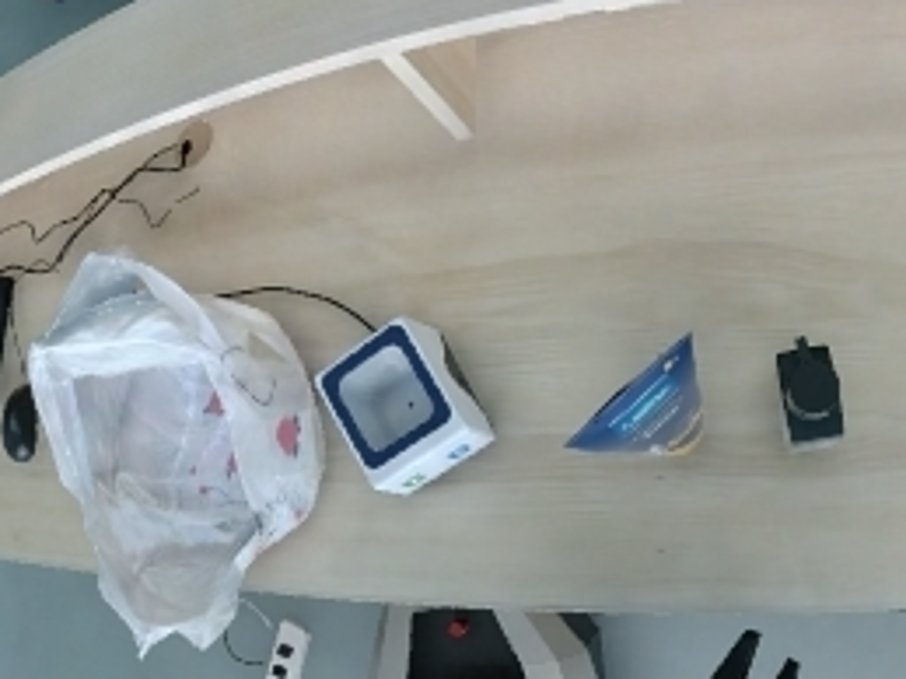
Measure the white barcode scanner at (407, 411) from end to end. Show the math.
Actual size: about 12.3 cm
Opposite edges: (367, 340), (442, 472)
Size in pixels = sqrt((442 - 367)^2 + (472 - 340)^2) = 152 px
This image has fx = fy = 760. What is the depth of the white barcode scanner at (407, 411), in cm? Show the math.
Depth = focal length * actual size / size in pixels = 760 * 12.3 / 152 = 61.5 cm
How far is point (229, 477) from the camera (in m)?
0.703
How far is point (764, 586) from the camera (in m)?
0.544
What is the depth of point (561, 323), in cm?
61.2
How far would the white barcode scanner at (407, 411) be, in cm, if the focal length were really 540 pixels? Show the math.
Depth = focal length * actual size / size in pixels = 540 * 12.3 / 152 = 43.7 cm
